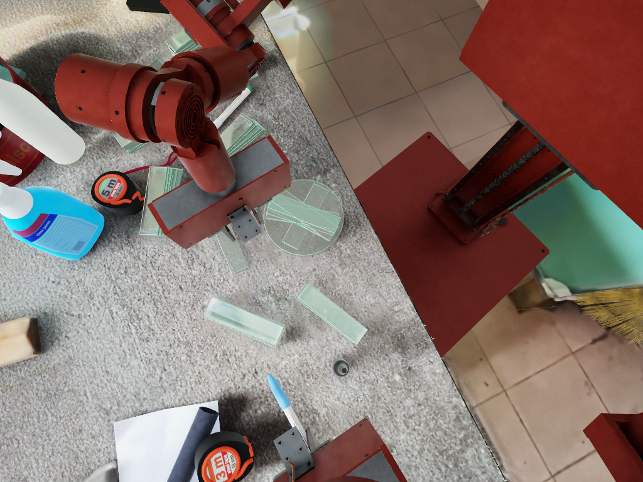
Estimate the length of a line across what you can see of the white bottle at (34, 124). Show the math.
Physical size ≈ 6.3 cm
Edges: (24, 140), (47, 107)
Apparent size = √((47 − 24)² + (140 − 107)²) = 40 px
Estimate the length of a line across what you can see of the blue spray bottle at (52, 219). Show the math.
Physical size ≈ 8.8 cm
Edges: (38, 249), (66, 193)
Apparent size = √((66 − 38)² + (249 − 193)²) = 63 px
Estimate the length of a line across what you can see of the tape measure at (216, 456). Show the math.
Physical size ≈ 8.2 cm
Edges: (194, 456), (254, 456)
Apparent size = 254 − 194 = 60 px
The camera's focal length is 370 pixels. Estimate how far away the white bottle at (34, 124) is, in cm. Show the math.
Distance = focal length × physical size ÷ apparent size = 370 × 6.3 ÷ 40 = 58.3 cm
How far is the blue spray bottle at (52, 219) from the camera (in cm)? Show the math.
Distance = focal length × physical size ÷ apparent size = 370 × 8.8 ÷ 63 = 51.7 cm
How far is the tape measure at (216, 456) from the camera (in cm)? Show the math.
Distance = focal length × physical size ÷ apparent size = 370 × 8.2 ÷ 60 = 50.6 cm
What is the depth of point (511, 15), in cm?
37.2
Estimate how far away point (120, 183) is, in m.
0.621
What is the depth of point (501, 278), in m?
1.165
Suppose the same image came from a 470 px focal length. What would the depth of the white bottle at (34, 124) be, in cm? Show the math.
Distance = focal length × physical size ÷ apparent size = 470 × 6.3 ÷ 40 = 74.0 cm
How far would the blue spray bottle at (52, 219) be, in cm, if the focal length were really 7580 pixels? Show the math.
Distance = focal length × physical size ÷ apparent size = 7580 × 8.8 ÷ 63 = 1058.8 cm
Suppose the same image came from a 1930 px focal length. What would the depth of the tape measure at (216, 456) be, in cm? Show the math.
Distance = focal length × physical size ÷ apparent size = 1930 × 8.2 ÷ 60 = 263.8 cm
